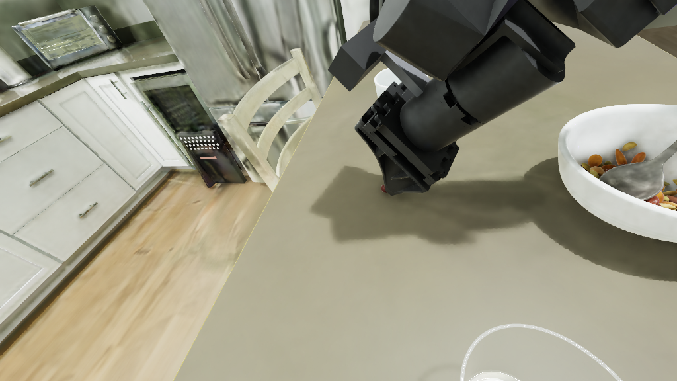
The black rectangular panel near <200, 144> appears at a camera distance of 68 inches.
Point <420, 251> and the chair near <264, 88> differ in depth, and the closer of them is point <420, 251>.
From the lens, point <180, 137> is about 68 inches away.
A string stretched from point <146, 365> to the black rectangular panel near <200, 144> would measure 49 inches.
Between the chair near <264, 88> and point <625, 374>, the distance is 32 inches.
